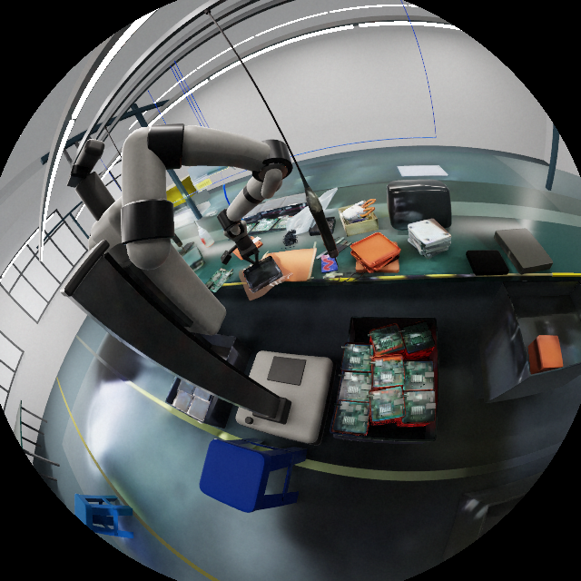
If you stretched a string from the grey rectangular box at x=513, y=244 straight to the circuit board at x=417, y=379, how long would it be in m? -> 0.626 metres
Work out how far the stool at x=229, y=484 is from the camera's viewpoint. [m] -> 0.570 metres
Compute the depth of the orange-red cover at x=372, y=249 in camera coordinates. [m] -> 0.669 metres
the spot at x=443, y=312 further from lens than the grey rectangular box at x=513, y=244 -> yes
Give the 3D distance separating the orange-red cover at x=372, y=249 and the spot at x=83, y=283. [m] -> 0.771 metres
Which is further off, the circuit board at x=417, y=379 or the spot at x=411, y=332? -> the spot at x=411, y=332
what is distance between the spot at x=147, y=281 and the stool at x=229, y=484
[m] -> 0.798 metres
